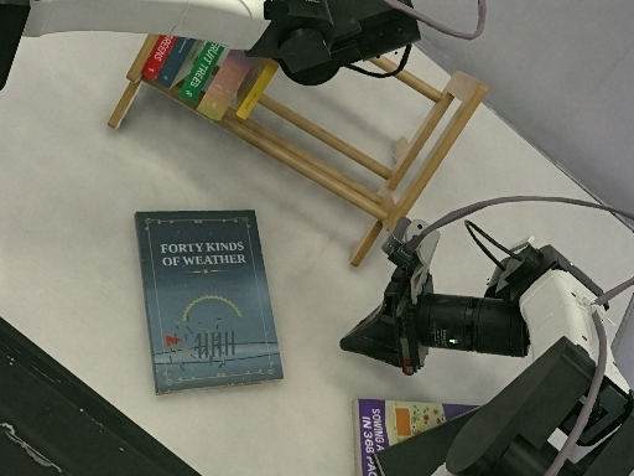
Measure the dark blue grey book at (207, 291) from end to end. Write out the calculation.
Actual size ≈ 21.2 cm
Edge pixels: (198, 211), (219, 387)
Size in the image = √((219 − 198)² + (387 − 211)²) = 177 px
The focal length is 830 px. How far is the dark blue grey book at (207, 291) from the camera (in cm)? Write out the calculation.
Distance = focal length × actual size ÷ size in the image = 830 × 21.2 ÷ 177 = 99.4 cm
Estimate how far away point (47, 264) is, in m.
0.910
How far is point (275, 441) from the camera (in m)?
0.936
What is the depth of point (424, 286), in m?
0.864
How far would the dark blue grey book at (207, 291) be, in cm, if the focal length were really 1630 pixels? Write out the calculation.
Distance = focal length × actual size ÷ size in the image = 1630 × 21.2 ÷ 177 = 195.2 cm
